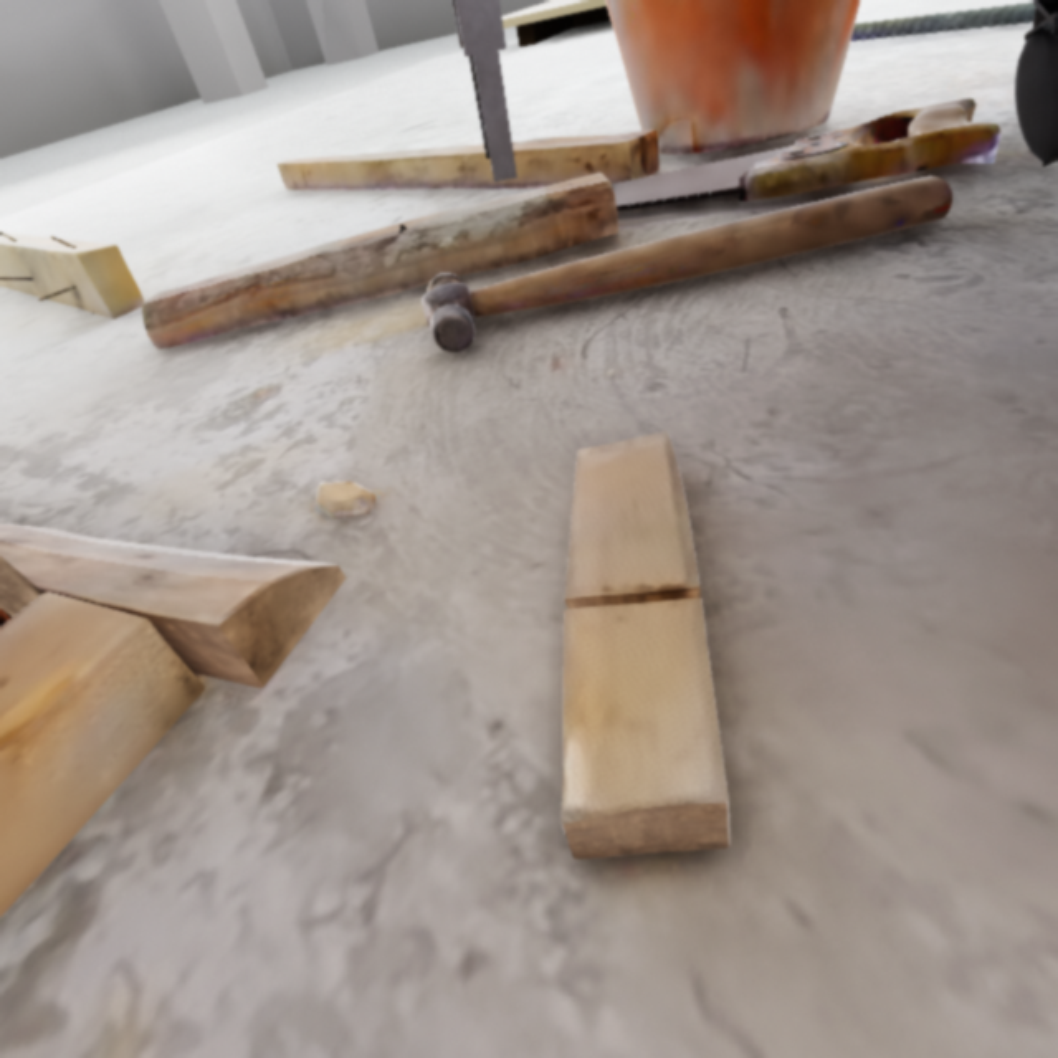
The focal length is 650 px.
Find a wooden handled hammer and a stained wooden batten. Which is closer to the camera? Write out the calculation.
Wooden handled hammer: pixel (840, 220), depth: about 39.6 cm
Stained wooden batten: pixel (458, 252), depth: about 48.6 cm
Compare the depths: 39.6 < 48.6
Answer: wooden handled hammer
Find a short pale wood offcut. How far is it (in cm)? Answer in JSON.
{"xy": [673, 802], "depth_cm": 14.0}
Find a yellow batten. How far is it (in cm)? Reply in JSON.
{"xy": [38, 266], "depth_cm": 67.1}
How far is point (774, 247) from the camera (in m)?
0.40
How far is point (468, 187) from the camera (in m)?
0.73
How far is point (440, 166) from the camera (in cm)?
73.9
